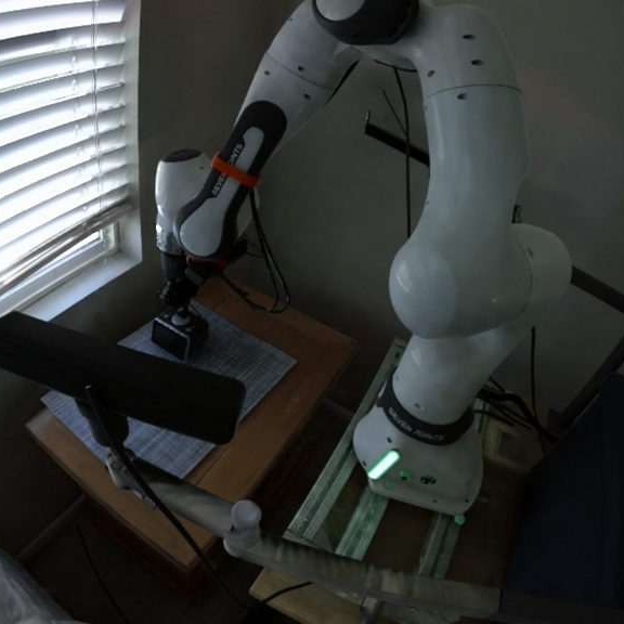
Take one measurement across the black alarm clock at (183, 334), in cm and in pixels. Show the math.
Real size ~ 11.4 cm
Opposite edges: (156, 317), (201, 345)
Size in pixels = sqrt((201 - 156)**2 + (345 - 317)**2) = 53 px
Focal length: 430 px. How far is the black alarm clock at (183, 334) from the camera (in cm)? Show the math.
Depth = focal length * real size / size in pixels = 430 * 11.4 / 53 = 92.5 cm
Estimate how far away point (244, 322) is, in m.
1.027
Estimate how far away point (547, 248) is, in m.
0.388
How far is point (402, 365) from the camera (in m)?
0.519
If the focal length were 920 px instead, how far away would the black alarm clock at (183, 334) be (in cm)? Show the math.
Depth = focal length * real size / size in pixels = 920 * 11.4 / 53 = 197.9 cm
